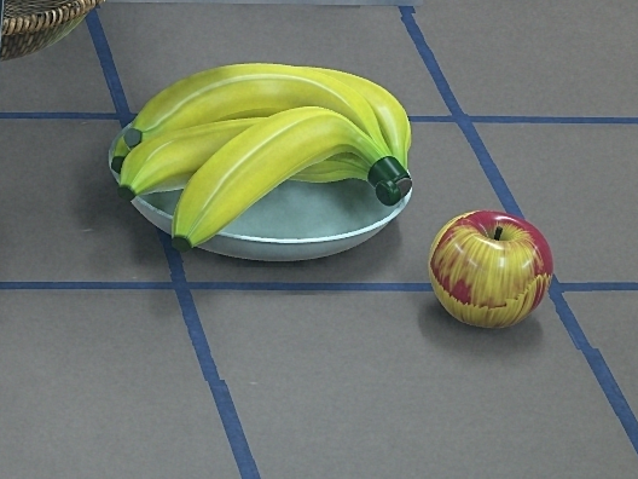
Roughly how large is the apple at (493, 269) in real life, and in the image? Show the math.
True size ≈ 7.7 cm
Opposite edges: (428, 269), (553, 269)
Size in pixels = 553 - 428 = 125 px
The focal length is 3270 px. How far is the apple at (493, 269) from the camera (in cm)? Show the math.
Depth = focal length × true size / size in pixels = 3270 × 7.7 / 125 = 201.4 cm
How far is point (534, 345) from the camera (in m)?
2.042
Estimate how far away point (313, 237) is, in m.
2.138
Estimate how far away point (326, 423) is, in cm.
193.8
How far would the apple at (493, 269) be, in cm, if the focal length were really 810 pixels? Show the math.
Depth = focal length × true size / size in pixels = 810 × 7.7 / 125 = 49.9 cm
